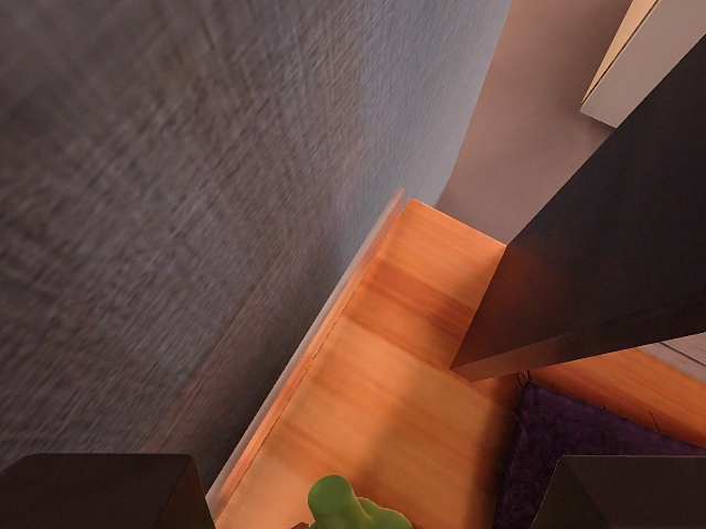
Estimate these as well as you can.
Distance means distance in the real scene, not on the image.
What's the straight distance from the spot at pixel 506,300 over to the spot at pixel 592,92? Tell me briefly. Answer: My estimate is 750 mm.
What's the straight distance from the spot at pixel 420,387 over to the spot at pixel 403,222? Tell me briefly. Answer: My estimate is 71 mm.
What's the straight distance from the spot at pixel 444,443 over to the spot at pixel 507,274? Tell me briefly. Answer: My estimate is 68 mm.
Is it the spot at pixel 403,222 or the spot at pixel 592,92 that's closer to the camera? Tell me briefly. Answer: Going with the spot at pixel 403,222.
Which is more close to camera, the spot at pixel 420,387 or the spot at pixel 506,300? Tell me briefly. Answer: The spot at pixel 506,300 is nearer.
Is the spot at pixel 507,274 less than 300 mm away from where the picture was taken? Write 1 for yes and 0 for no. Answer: 1
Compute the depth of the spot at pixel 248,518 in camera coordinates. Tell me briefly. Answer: About 166 mm.
